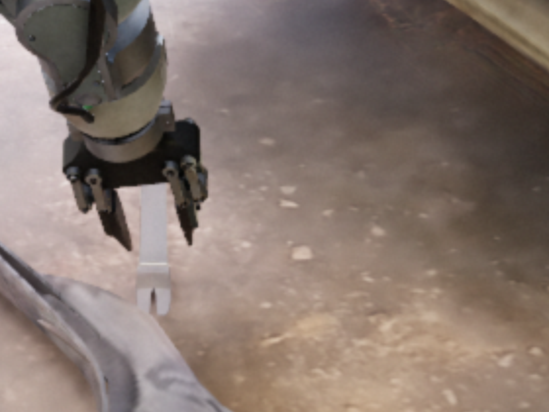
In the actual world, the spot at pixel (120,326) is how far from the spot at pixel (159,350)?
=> 1.4 inches.
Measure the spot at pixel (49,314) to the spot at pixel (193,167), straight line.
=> 6.1 inches.
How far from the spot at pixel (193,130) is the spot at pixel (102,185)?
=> 2.9 inches.
